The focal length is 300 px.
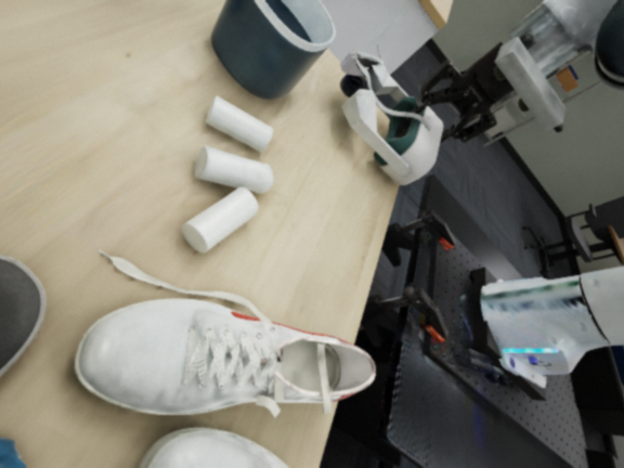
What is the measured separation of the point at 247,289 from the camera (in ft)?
1.029

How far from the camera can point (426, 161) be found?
0.524 metres

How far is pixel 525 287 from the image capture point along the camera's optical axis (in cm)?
54.7

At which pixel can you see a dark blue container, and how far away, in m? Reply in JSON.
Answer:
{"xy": [281, 40], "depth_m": 0.354}

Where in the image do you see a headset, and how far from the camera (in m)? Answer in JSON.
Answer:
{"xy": [406, 163], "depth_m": 0.525}

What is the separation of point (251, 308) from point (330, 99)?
0.431m

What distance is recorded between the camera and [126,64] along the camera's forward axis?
1.027ft

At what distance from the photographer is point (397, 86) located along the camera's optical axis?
0.597m

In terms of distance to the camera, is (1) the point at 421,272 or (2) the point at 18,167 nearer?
(2) the point at 18,167

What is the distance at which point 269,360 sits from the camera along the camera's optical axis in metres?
0.222

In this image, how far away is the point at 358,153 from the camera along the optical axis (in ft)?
1.795

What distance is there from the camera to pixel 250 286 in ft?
1.042

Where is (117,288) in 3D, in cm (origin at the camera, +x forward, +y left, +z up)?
(23.8, 16.4, -4.6)

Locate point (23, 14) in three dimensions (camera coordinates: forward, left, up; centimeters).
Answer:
(26.3, 27.4, 20.7)

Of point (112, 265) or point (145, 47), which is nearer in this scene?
point (112, 265)

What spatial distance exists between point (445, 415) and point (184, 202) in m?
0.500

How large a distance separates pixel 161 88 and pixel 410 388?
1.712 feet

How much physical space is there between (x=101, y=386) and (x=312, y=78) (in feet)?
1.762

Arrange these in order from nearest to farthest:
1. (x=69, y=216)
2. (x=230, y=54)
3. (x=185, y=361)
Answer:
(x=185, y=361) → (x=69, y=216) → (x=230, y=54)
